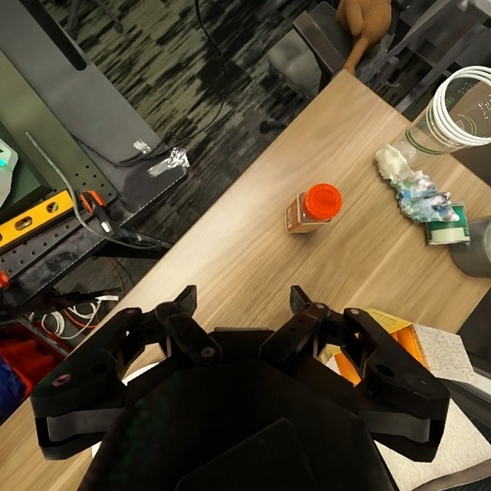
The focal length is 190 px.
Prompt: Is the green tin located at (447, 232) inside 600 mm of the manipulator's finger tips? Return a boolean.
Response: true

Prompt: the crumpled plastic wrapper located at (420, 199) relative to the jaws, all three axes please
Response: Estimate: 282 mm to the right, 92 mm up and 141 mm forward.

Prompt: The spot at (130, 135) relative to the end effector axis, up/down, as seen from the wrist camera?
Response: Should be 236 mm up.

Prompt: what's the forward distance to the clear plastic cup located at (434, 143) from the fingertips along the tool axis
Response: Still 107 mm.

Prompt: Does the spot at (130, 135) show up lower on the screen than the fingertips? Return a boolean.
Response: False.

